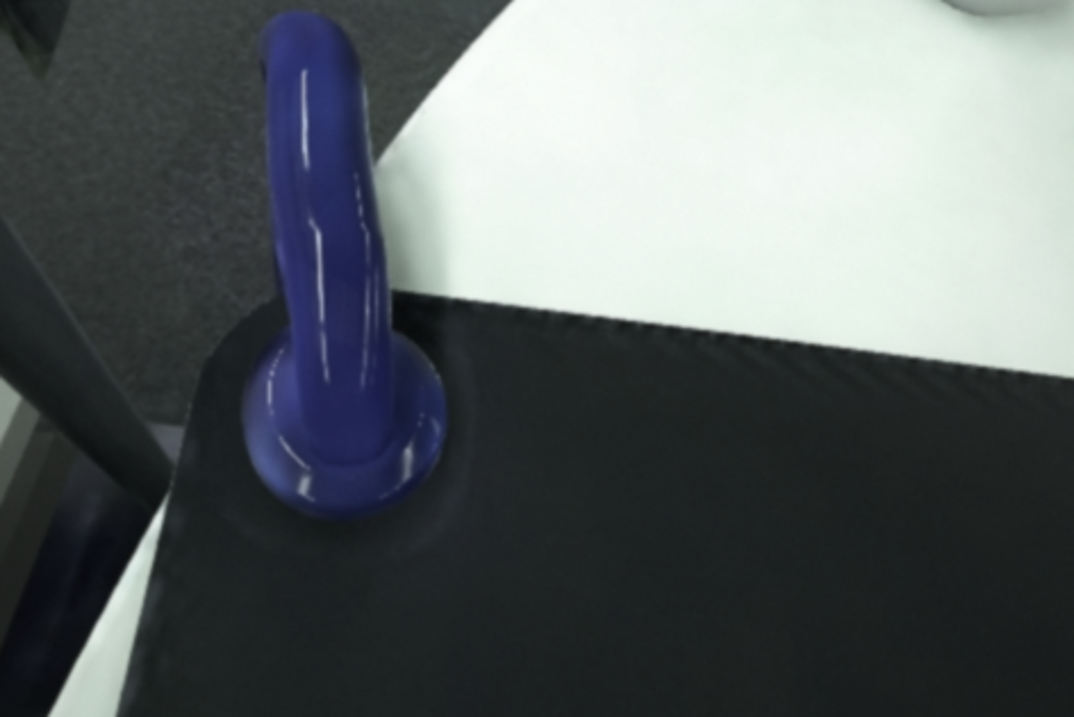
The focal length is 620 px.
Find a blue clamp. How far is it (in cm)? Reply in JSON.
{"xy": [315, 390], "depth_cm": 7.8}
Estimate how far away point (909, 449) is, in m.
0.115
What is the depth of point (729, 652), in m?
0.091
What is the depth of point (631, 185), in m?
0.134
